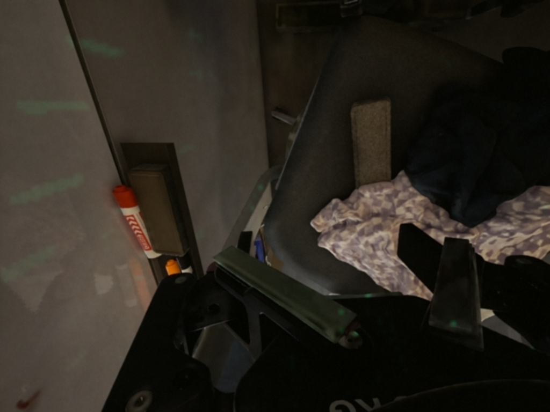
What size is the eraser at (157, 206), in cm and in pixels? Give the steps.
Physical span ≈ 12.9 cm
Opposite edges: (147, 163), (169, 254)
Span in pixels = √((169 - 147)² + (254 - 163)²) = 94 px
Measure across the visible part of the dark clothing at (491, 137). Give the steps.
Physical span ≈ 17.2 cm
Opposite edges: (461, 83), (523, 193)
Span in pixels = √((523 - 461)² + (193 - 83)²) = 126 px
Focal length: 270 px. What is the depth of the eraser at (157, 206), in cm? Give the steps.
Distance = focal length × physical span / span in pixels = 270 × 12.9 / 94 = 37.1 cm
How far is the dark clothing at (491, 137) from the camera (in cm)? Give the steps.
Distance = focal length × physical span / span in pixels = 270 × 17.2 / 126 = 36.9 cm
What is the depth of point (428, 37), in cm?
37.5
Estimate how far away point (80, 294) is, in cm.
29.9
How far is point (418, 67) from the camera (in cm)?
37.8
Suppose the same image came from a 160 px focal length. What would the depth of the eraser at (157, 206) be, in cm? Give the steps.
Distance = focal length × physical span / span in pixels = 160 × 12.9 / 94 = 22.0 cm
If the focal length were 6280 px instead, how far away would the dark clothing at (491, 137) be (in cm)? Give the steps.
Distance = focal length × physical span / span in pixels = 6280 × 17.2 / 126 = 857.3 cm
